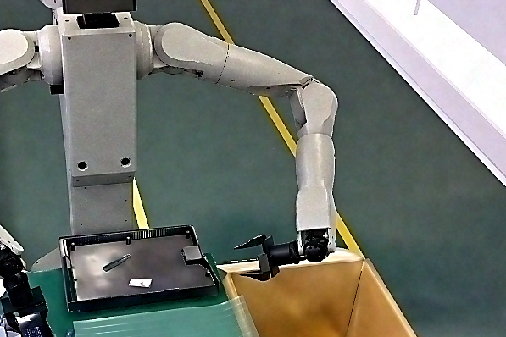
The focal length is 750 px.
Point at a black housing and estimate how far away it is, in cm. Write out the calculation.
Position in the image: (180, 273)
Edges: (62, 275), (206, 258)
Span in pixels = √((206 - 62)² + (275 - 258)²) = 145 px
Real span ≈ 42.3 cm
Distance from the camera = focal length · real span / span in pixels = 750 · 42.3 / 145 = 218.8 cm
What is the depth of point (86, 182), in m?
2.15
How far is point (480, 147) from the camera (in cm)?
70.2
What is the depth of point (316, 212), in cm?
195.2
